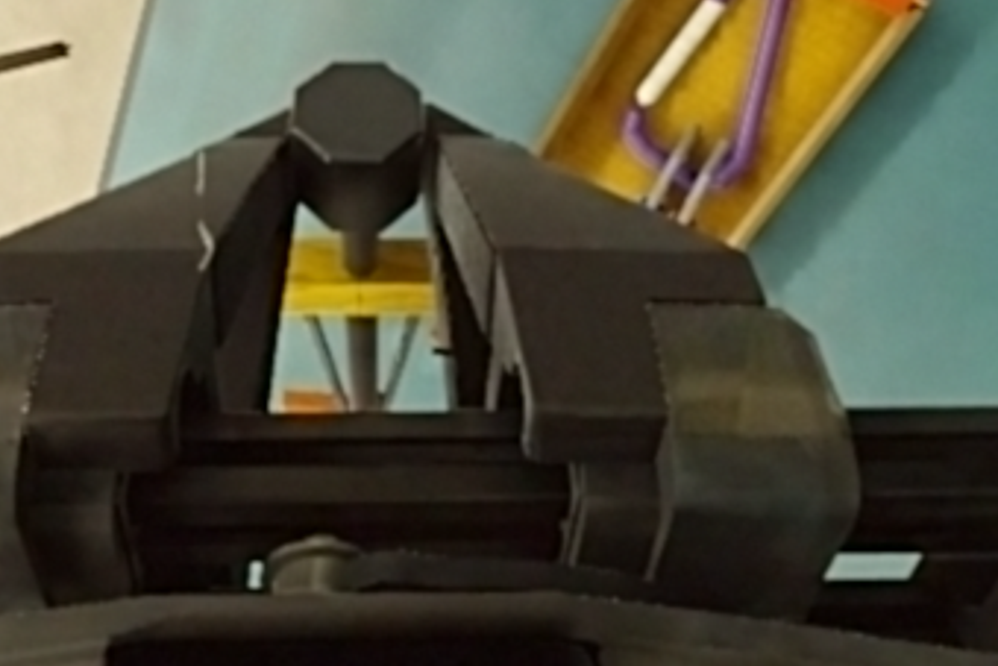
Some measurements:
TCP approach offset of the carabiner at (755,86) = 15.4 centimeters
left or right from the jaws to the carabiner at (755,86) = right
